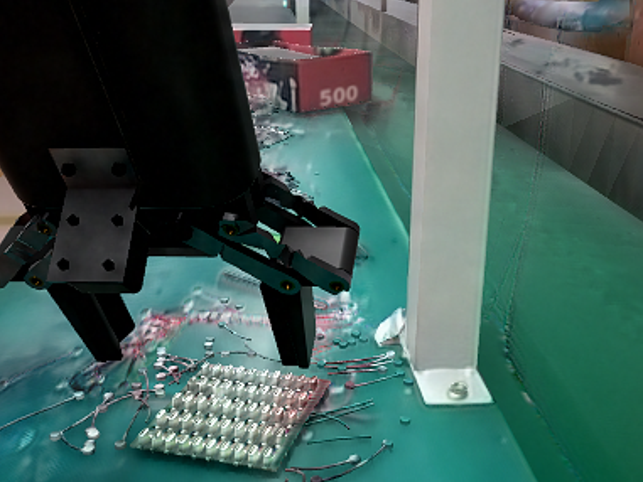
Query: How far is the scattered wired components located at (137,386) from me, looking through this camera (millimeters)?
Result: Looking through the camera, the scattered wired components located at (137,386) are about 453 mm away.
Query: How far is the surface at (46,139) from me, looking through this camera (millimeters)?
Result: The distance from the camera to the surface at (46,139) is 260 mm.
Query: Along the viewing direction, how far away is the circuit board located at (205,412) (millimeters)?
Result: The circuit board located at (205,412) lies at roughly 422 mm from the camera.
Query: If I'm looking through this camera, how far away is the white upright post located at (439,300) (millimeters)?
Result: The distance between the lens and the white upright post located at (439,300) is 443 mm.
Query: Is the surface at (63,14) set back farther from the camera than the surface at (424,63)?
Result: Nope
Query: From the camera, how far is the surface at (517,467) (millimeters)?
Result: As far as I can tell, the surface at (517,467) is 374 mm from the camera.
Query: I'd like the distance from the camera to the surface at (264,439). [millimeters]
Result: The camera sees the surface at (264,439) at a depth of 391 mm.
Query: Distance of the surface at (464,139) from the lens (millimeters)?
Result: The camera depth at the surface at (464,139) is 409 mm.
